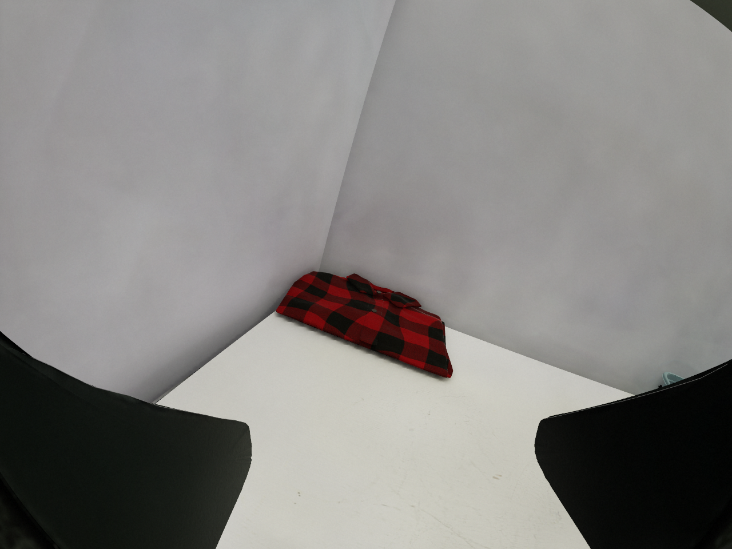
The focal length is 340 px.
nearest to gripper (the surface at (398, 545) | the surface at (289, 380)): the surface at (398, 545)
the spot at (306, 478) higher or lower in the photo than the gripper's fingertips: lower
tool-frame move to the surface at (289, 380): left by 4 inches, down by 7 inches, forward by 12 inches
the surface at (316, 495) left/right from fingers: left by 2 inches
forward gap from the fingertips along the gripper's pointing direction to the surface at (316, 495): 5 inches
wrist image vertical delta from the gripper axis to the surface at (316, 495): down by 8 inches
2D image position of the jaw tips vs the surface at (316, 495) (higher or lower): higher
